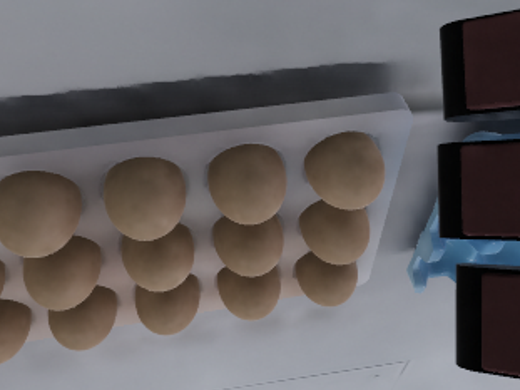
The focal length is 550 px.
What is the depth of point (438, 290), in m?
0.50
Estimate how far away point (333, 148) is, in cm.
28.1
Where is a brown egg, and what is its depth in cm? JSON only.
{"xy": [139, 213], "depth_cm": 25.9}
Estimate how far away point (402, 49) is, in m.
0.29
